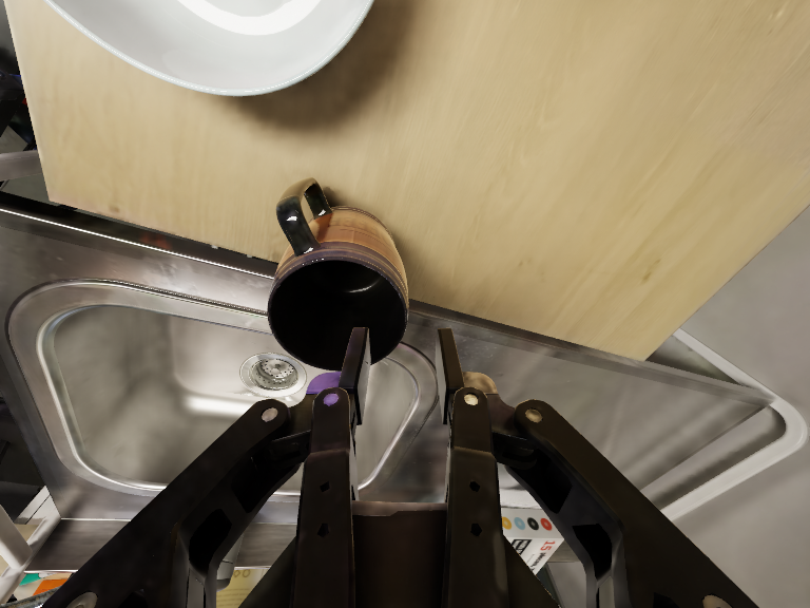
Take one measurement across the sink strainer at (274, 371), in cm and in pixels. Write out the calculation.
Actual size ~ 6.3 cm
Edges: (274, 358), (274, 389)
Apparent size = 389 - 358 = 31 px
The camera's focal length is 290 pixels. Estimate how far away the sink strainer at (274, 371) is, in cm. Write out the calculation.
Distance = focal length * actual size / apparent size = 290 * 6.3 / 31 = 58.9 cm
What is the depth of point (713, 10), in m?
0.20
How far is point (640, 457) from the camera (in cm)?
58.4
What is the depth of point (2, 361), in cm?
29.6
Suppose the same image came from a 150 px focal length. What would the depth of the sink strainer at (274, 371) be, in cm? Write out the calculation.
Distance = focal length * actual size / apparent size = 150 * 6.3 / 31 = 30.5 cm
